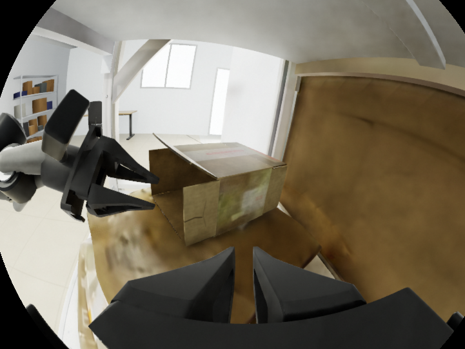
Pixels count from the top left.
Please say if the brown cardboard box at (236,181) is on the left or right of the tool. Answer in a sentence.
Relative to the gripper, the brown cardboard box at (236,181) is on the left.

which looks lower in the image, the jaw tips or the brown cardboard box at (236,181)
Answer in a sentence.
In the image, the jaw tips appear lower than the brown cardboard box at (236,181).

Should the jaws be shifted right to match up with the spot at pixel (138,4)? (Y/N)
N.

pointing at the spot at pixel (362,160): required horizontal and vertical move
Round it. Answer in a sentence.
For a straight-on approach to the spot at pixel (362,160), shift the end effector 21 cm right and 5 cm up.

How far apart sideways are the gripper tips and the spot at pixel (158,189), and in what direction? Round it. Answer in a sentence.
To be in line with the spot at pixel (158,189), the fingertips should slide 16 cm left.

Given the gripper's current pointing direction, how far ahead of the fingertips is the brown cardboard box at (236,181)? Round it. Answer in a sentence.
Counting only the direction the gripper points, the brown cardboard box at (236,181) is ahead of the jaw tips by 13 cm.

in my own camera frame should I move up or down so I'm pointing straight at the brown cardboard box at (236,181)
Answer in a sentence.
To point straight at the brown cardboard box at (236,181), the robot's hand shifts in its camera picture up.

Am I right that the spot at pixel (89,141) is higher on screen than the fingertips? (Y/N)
Y.

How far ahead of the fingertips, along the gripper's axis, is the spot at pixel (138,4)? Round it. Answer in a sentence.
The remaining forward travel before the fingers are even with the spot at pixel (138,4) is 6 cm.

